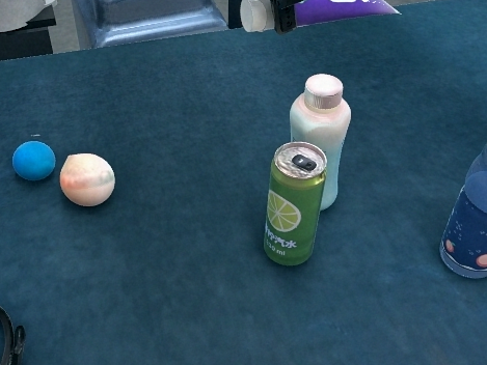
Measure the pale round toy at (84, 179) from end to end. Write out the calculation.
Real size: about 6.2 cm
Edges: (60, 179), (115, 179)
Size in the image = 115 - 60 = 55 px
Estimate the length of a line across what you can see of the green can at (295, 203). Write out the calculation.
Real size: about 5.4 cm
Edges: (268, 201), (320, 206)
Size in the image = sqrt((320 - 268)^2 + (206 - 201)^2) = 52 px
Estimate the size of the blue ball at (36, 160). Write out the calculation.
Real size: about 4.9 cm
Edges: (12, 160), (54, 160)
Size in the image = 54 - 12 = 42 px
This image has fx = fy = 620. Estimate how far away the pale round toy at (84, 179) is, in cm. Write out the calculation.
Distance from the camera = focal length * real size / size in the image = 620 * 6.2 / 55 = 69.9 cm
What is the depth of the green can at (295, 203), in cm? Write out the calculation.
Distance from the camera = focal length * real size / size in the image = 620 * 5.4 / 52 = 64.4 cm
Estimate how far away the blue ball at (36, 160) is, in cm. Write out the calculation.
Distance from the camera = focal length * real size / size in the image = 620 * 4.9 / 42 = 72.3 cm
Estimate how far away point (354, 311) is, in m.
0.664
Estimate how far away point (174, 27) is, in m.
1.137
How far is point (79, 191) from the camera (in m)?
0.720
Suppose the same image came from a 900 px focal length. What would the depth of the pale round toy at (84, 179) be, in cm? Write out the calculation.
Distance from the camera = focal length * real size / size in the image = 900 * 6.2 / 55 = 101.5 cm
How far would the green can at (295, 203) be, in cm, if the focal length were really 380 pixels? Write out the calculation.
Distance from the camera = focal length * real size / size in the image = 380 * 5.4 / 52 = 39.5 cm
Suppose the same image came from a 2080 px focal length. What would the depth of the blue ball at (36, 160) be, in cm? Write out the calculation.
Distance from the camera = focal length * real size / size in the image = 2080 * 4.9 / 42 = 242.7 cm
